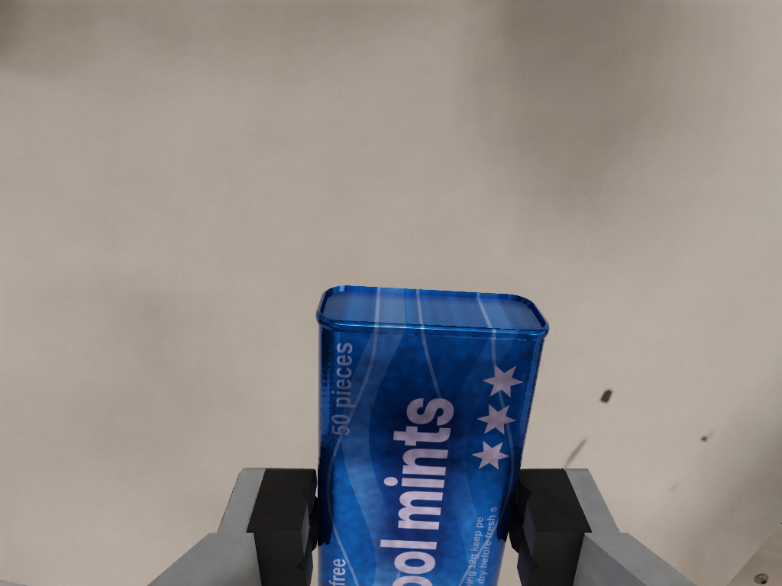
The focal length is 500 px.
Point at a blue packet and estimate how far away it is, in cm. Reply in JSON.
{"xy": [418, 419], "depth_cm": 8.8}
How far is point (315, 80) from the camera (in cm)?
18.4
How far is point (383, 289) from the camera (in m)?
0.096
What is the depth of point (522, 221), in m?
0.204
